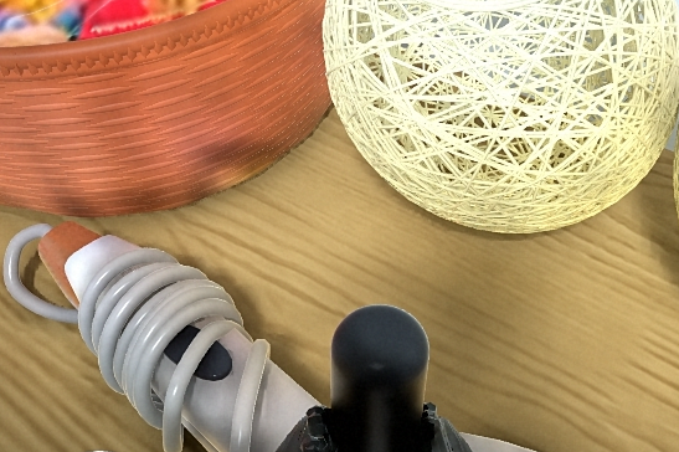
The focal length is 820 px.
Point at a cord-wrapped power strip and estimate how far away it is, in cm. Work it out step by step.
Position in the image: (132, 292)
Endpoints: (108, 385), (214, 281)
Size in the image = sqrt((214 - 108)^2 + (385 - 281)^2) = 148 px
True size ≈ 4.6 cm
Distance = focal length * true size / size in the image = 820 * 4.6 / 148 = 25.5 cm
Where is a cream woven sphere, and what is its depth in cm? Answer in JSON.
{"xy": [636, 145], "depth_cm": 27.2}
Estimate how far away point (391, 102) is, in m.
0.26
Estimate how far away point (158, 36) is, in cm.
27.2
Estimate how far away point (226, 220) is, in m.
0.34
